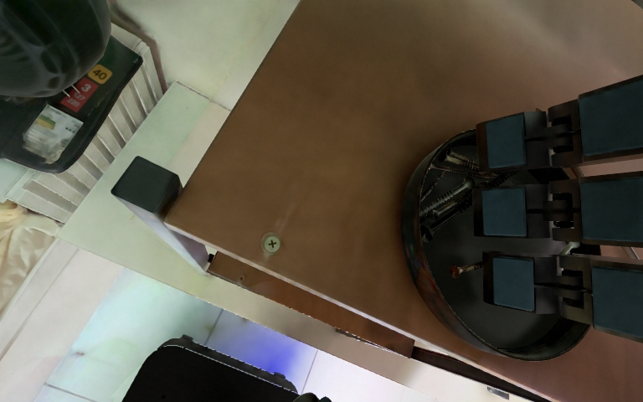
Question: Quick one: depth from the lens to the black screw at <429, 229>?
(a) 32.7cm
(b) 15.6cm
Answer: (b)

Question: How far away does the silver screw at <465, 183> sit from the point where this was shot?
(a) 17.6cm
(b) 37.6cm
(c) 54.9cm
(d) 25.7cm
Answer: (a)

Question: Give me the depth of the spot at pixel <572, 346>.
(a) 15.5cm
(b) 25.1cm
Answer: (a)

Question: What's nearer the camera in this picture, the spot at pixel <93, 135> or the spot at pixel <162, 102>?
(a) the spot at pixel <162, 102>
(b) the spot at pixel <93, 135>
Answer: (b)

